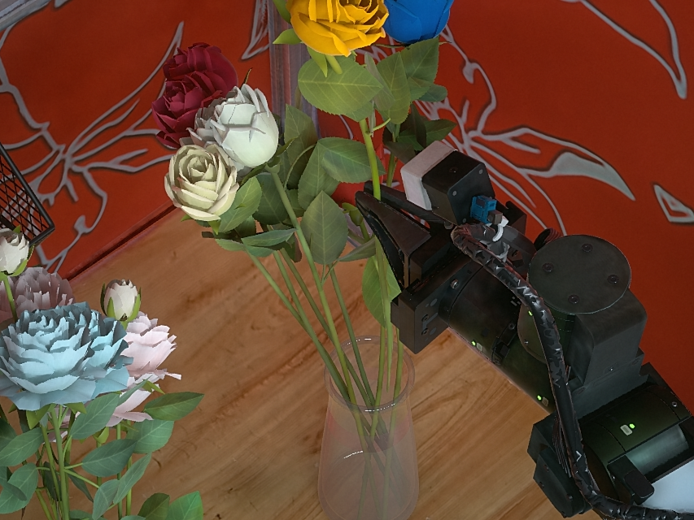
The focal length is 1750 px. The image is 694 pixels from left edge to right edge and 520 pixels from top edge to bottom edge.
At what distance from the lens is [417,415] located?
1.566 meters

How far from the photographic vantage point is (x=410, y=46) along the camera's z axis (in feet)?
4.024

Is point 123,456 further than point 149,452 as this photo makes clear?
No

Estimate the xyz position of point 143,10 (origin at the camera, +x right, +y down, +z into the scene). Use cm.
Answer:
(-17.6, -21.7, 151.1)

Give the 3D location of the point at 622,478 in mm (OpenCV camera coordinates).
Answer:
(161, 128, 1021)

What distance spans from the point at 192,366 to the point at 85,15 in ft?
1.122

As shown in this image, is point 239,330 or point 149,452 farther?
point 239,330

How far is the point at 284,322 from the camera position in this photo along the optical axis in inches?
64.04

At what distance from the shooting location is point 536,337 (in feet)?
3.396

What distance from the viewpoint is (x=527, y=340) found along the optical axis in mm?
1045

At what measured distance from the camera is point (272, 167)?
1168mm

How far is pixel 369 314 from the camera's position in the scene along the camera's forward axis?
163.1 centimetres

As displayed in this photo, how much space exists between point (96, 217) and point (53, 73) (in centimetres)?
21.1

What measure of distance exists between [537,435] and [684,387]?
0.520 m

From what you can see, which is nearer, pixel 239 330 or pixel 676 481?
pixel 676 481

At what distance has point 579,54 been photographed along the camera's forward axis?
53.53 inches

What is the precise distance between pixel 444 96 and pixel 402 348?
8.67 inches
